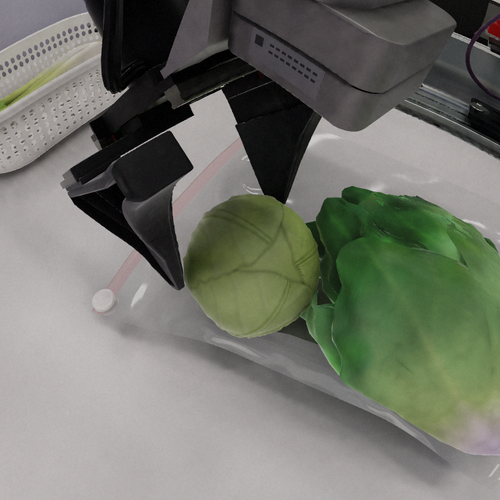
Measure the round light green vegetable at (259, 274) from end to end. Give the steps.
Actual size ≈ 8.1 cm
Endpoints: (213, 206), (291, 322)
Size in the image = √((291 − 213)² + (322 − 206)²) = 140 px
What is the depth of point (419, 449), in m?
0.18
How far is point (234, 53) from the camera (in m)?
0.08
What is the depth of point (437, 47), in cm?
6.2
